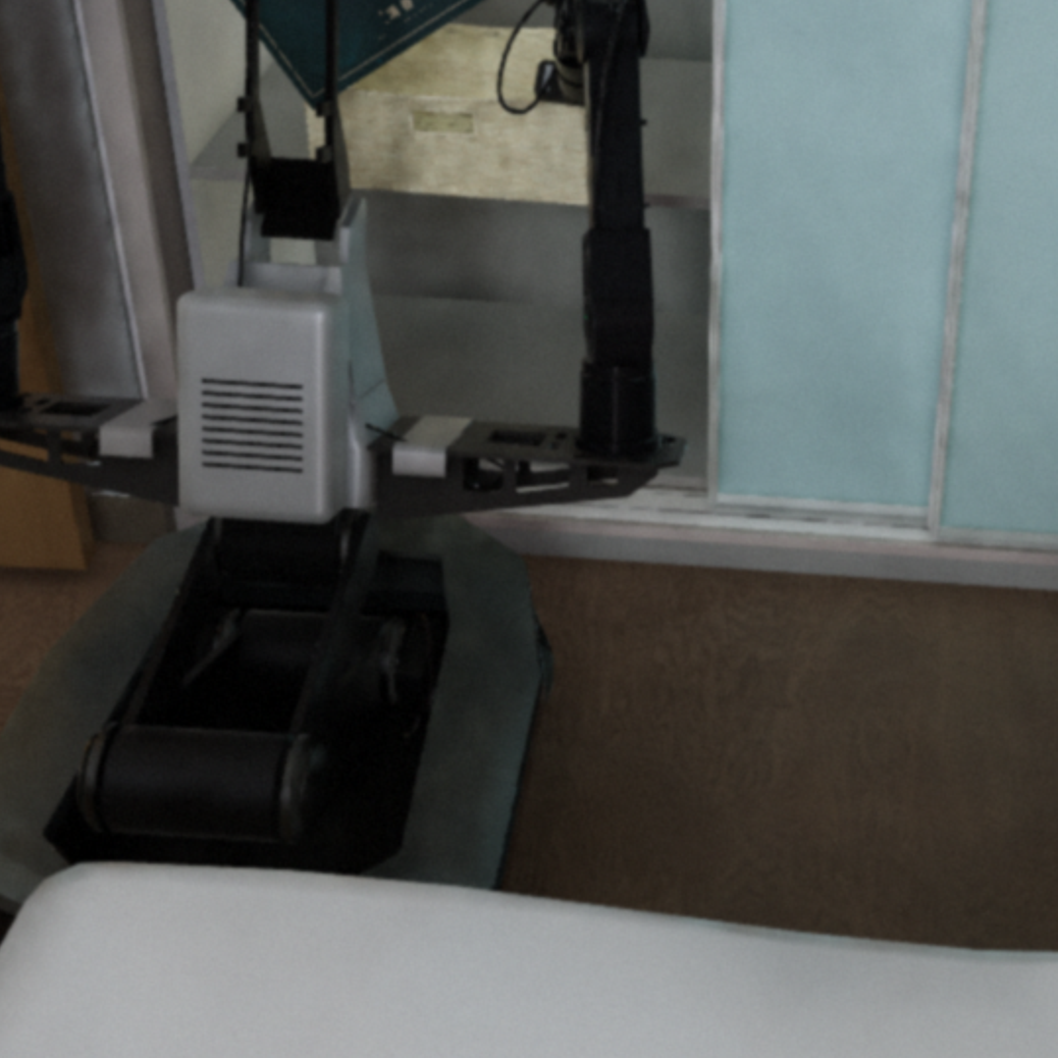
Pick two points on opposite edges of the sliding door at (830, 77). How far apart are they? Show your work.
True size ~ 30.7 cm
Edge pixels: (712, 70), (965, 86)
Apparent size = sqrt((965 - 712)**2 + (86 - 70)**2) = 254 px
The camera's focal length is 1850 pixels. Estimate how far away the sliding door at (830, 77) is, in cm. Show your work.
Depth = focal length * true size / apparent size = 1850 * 30.7 / 254 = 223.6 cm
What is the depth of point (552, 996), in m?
1.21
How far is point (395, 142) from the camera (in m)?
2.35
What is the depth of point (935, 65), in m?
2.23
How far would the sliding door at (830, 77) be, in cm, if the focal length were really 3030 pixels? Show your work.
Depth = focal length * true size / apparent size = 3030 * 30.7 / 254 = 366.2 cm
